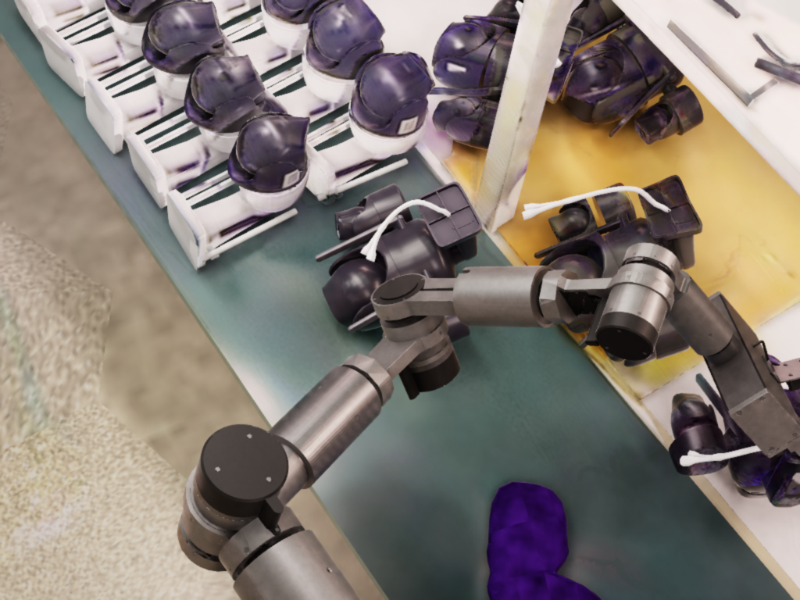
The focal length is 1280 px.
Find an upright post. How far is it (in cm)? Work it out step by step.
Pixel: (526, 75)
Opposite edges: (498, 107), (540, 119)
Span in the image = √((540 - 498)² + (119 - 107)²) = 44 px
Physical span ≈ 5.0 cm
Depth = focal length · physical span / span in the image = 1280 · 5.0 / 44 = 145.5 cm
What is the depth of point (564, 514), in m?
1.467
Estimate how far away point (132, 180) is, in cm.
166.4
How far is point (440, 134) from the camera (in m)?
1.728
